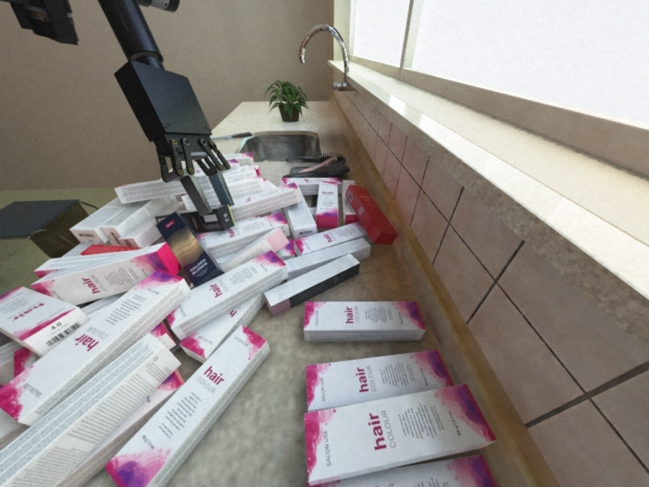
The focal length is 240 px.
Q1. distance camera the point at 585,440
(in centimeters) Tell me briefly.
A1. About 16.2 centimetres from the camera.

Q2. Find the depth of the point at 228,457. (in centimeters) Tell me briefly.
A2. 24.3 centimetres from the camera.

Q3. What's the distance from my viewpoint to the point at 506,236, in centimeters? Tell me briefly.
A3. About 22.0 centimetres.

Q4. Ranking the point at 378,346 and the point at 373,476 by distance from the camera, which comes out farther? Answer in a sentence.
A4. It would be the point at 378,346.

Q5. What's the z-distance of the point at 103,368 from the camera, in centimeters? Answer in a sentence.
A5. It's roughly 24.8 centimetres from the lens.

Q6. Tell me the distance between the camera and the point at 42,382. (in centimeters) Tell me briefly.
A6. About 21.9 centimetres from the camera.

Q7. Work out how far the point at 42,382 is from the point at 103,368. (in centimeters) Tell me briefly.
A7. ~4.0 centimetres

